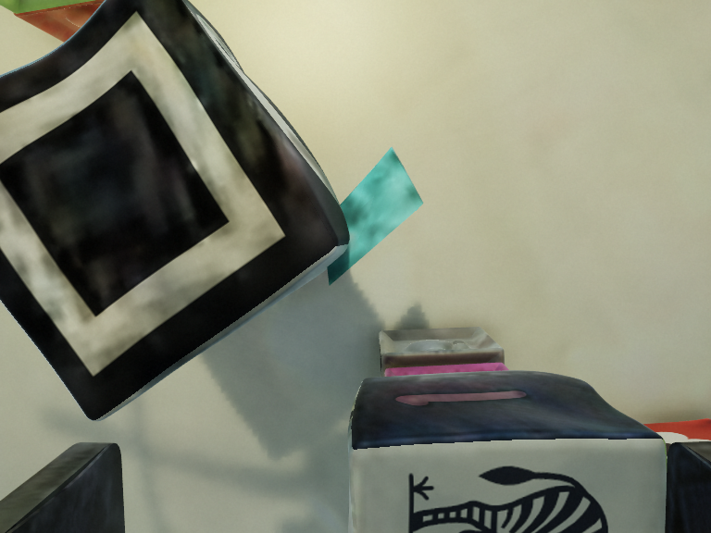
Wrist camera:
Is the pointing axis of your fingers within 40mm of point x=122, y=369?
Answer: no
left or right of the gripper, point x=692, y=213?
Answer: right
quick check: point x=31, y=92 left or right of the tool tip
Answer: left
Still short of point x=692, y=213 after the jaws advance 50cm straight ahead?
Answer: no
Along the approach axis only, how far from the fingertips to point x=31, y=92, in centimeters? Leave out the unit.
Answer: 3.2
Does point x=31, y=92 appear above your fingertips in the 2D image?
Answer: yes
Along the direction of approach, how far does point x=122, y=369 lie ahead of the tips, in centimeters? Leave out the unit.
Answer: 3.2
